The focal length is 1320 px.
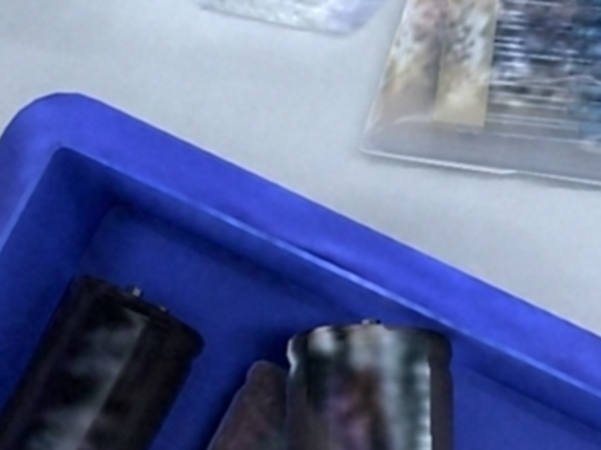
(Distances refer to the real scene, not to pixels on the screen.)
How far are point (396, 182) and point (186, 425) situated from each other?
65 millimetres

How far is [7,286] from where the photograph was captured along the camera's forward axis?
222 millimetres

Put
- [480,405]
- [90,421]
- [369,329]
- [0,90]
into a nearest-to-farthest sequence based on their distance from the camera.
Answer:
[369,329], [90,421], [480,405], [0,90]

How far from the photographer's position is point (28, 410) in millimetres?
232

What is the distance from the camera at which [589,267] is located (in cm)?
26.3

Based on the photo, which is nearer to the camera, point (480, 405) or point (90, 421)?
point (90, 421)

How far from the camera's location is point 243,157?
0.891ft

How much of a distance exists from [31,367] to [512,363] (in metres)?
0.086

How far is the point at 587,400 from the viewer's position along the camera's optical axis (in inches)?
8.43

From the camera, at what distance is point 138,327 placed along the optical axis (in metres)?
0.234

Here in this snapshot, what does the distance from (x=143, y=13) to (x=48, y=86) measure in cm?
2.5

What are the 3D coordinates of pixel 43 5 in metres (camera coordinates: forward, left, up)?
(0.281, 0.054, 0.046)

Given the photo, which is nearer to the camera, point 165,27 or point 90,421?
point 90,421

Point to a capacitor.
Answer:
(348, 421)

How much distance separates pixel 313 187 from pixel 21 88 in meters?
0.064

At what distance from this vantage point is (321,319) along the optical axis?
259 mm

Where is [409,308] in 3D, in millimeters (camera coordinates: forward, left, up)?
(207, -17, -13)

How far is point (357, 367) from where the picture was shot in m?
0.204
